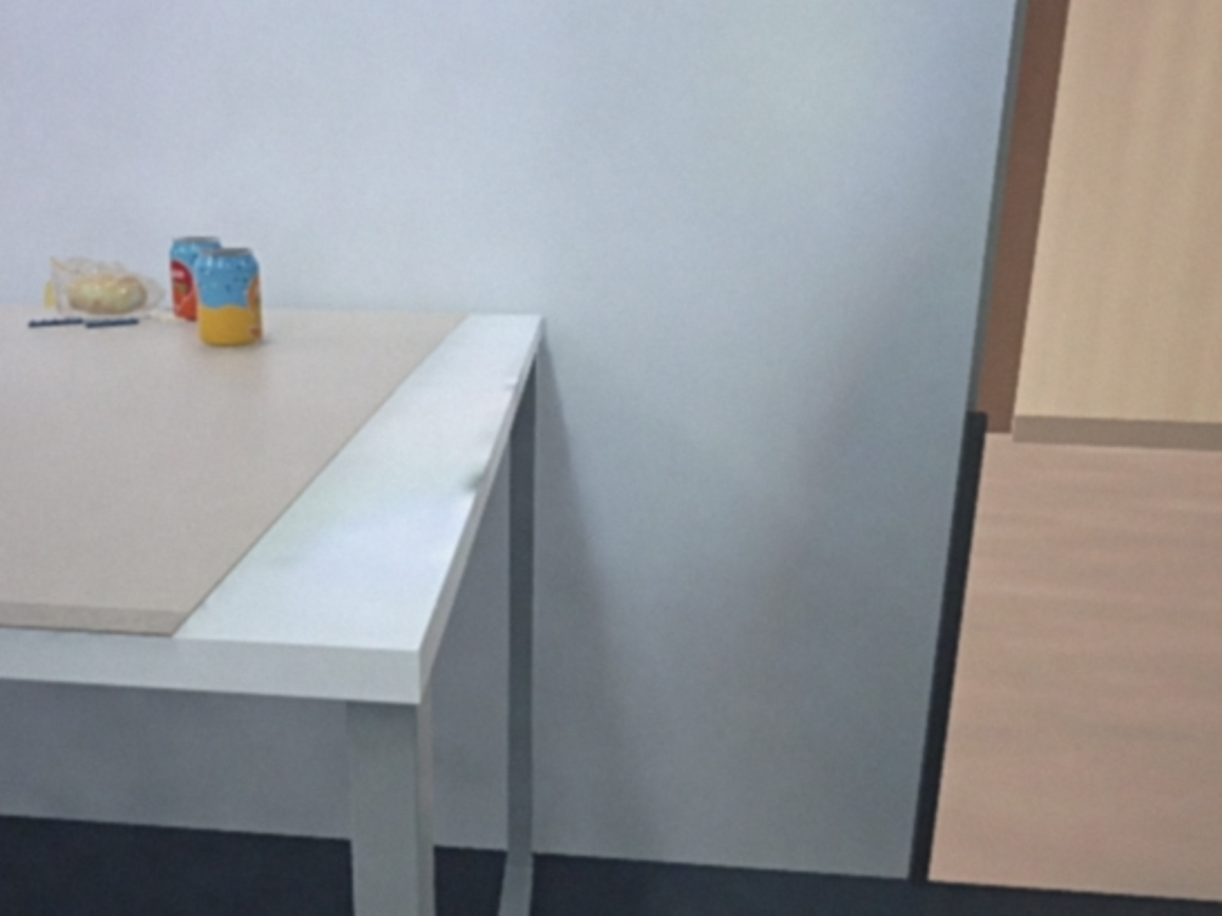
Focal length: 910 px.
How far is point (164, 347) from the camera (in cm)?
89.4
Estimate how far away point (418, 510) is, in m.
0.48
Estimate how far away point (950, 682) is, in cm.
116.6
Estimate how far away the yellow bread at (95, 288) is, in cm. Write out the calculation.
Real size ~ 13.4 cm
Edge pixels: (45, 286), (165, 292)
Size in the image = sqrt((165 - 45)**2 + (292 - 286)**2) = 120 px
Depth = focal length * real size / size in the image = 910 * 13.4 / 120 = 101.6 cm
